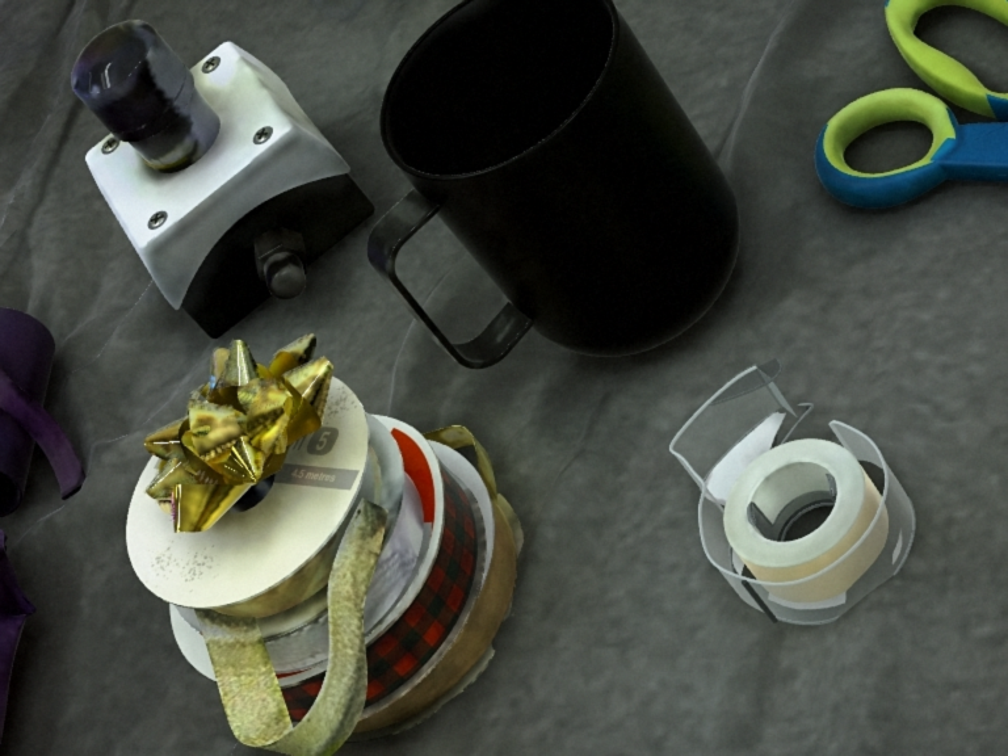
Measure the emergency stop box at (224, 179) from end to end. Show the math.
Physical span ≈ 11.3 cm
Edges: (126, 21), (297, 296)
Span in the image = sqrt((297 - 126)^2 + (296 - 21)^2) = 324 px
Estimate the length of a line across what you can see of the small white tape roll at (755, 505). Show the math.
Physical span ≈ 5.7 cm
Edges: (711, 561), (863, 433)
Span in the image = sqrt((863 - 711)^2 + (561 - 433)^2) = 199 px
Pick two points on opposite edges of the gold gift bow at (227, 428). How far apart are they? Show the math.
Physical span ≈ 6.6 cm
Edges: (155, 503), (316, 338)
Span in the image = sqrt((316 - 155)^2 + (503 - 338)^2) = 231 px
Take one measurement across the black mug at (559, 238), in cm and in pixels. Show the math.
Physical span ≈ 12.2 cm
Edges: (426, 30), (634, 354)
Span in the image = sqrt((634 - 426)^2 + (354 - 30)^2) = 385 px
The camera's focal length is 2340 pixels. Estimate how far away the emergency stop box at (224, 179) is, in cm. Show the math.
Depth = focal length * physical span / span in the image = 2340 * 11.3 / 324 = 81.6 cm
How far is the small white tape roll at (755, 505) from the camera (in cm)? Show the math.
Depth = focal length * physical span / span in the image = 2340 * 5.7 / 199 = 67.0 cm
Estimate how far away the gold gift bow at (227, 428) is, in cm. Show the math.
Depth = focal length * physical span / span in the image = 2340 * 6.6 / 231 = 66.9 cm
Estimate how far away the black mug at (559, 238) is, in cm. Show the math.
Depth = focal length * physical span / span in the image = 2340 * 12.2 / 385 = 74.2 cm
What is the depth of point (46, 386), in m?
0.890
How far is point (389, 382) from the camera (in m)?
0.810
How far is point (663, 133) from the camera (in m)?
0.709
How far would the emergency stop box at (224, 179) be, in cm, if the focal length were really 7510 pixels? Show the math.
Depth = focal length * physical span / span in the image = 7510 * 11.3 / 324 = 261.9 cm
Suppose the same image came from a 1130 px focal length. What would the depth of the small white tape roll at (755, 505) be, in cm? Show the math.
Depth = focal length * physical span / span in the image = 1130 * 5.7 / 199 = 32.4 cm
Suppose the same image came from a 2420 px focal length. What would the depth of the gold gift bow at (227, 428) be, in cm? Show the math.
Depth = focal length * physical span / span in the image = 2420 * 6.6 / 231 = 69.1 cm
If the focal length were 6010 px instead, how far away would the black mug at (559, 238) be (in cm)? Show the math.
Depth = focal length * physical span / span in the image = 6010 * 12.2 / 385 = 190.4 cm
